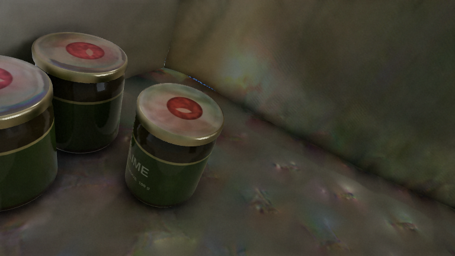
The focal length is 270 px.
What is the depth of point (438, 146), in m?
0.244
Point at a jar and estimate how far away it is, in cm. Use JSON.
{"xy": [167, 173], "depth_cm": 14.4}
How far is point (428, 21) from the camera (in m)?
0.209
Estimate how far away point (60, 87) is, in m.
0.142
